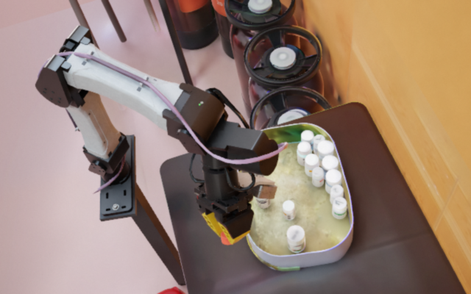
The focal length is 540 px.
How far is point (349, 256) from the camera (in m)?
1.073
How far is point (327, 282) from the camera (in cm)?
105.2
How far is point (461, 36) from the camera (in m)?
0.761
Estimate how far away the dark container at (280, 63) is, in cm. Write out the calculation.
Physical size ≈ 21.9 cm
Edge pixels: (246, 70), (321, 56)
Size in pixels = sqrt((321 - 246)^2 + (70 - 56)^2) = 76 px
Depth = focal length * physical size / size in pixels = 540 * 21.9 / 76 = 155.6 cm
